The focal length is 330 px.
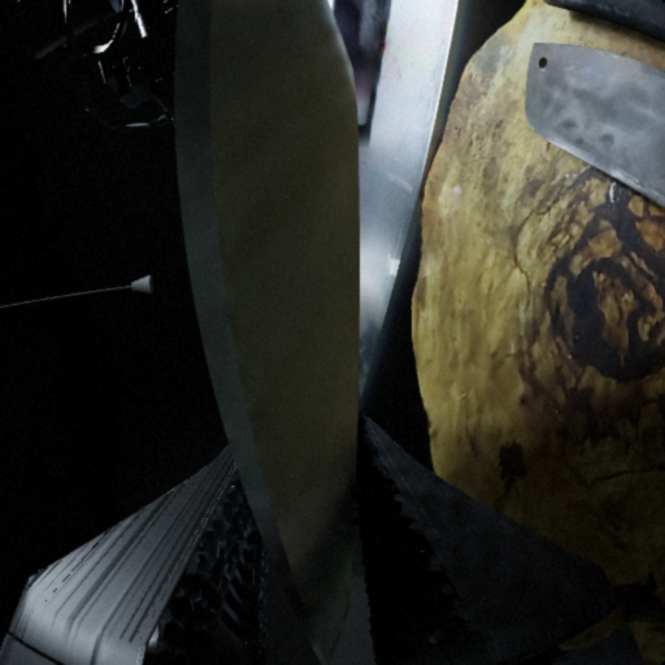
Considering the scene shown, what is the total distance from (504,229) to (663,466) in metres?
0.258

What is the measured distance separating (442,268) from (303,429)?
1.328 ft

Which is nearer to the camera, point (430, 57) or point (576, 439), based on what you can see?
point (576, 439)

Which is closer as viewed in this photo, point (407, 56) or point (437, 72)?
point (437, 72)

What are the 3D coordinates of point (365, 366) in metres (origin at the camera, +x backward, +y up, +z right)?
(-0.696, -0.074, 0.071)

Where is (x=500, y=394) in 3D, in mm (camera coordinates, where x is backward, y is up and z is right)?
(-310, -65, 177)

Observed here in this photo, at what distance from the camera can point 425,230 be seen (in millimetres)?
429

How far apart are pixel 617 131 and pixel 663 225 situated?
0.246 ft

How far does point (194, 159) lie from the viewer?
0.015 metres

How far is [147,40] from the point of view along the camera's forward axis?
0.090 metres

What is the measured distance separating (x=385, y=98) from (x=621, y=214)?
460mm

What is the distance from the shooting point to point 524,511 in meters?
0.263

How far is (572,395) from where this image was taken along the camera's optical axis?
0.221m

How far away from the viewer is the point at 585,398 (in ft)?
0.682

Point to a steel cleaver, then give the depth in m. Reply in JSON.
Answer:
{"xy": [586, 104], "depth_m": 0.158}

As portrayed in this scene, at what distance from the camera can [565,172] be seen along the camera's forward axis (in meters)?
0.203

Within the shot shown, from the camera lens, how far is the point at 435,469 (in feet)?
1.415

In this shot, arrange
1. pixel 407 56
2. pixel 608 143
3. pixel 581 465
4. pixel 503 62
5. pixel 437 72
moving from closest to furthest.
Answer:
pixel 608 143, pixel 581 465, pixel 503 62, pixel 437 72, pixel 407 56
